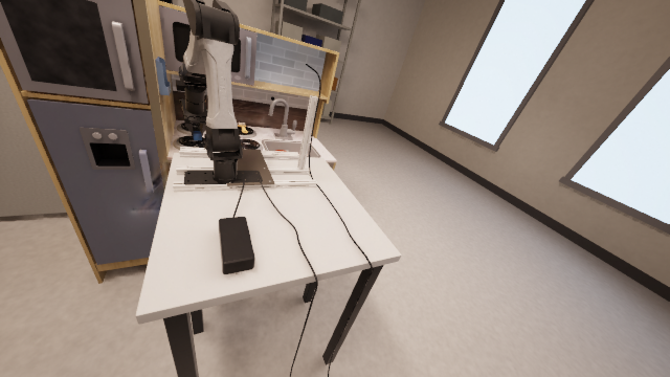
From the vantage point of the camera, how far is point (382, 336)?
106.6 centimetres

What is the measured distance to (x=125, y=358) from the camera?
2.582ft

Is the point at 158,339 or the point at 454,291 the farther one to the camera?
the point at 454,291

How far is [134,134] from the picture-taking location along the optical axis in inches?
28.66

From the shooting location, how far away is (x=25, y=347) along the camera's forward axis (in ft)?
2.467

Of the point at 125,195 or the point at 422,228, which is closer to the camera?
the point at 125,195

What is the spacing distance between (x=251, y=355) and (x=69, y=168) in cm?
88.5

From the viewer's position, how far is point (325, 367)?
90.9 centimetres

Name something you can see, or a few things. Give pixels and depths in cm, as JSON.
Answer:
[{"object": "toy kitchen door", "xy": [123, 149], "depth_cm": 77.6}, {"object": "power supply", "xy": [239, 237], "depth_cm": 47.1}]

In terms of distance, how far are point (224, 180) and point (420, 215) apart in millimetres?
1827

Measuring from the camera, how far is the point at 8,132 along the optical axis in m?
0.928

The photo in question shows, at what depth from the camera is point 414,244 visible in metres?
1.698

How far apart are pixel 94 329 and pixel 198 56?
1.034 m

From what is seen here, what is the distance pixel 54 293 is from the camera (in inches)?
35.25

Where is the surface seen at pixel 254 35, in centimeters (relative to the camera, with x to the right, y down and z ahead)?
(-31.5, -60.4, 89.7)

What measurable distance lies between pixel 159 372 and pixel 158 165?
0.709 meters

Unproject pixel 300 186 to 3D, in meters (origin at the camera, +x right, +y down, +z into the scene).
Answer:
(-0.111, -0.005, 0.746)
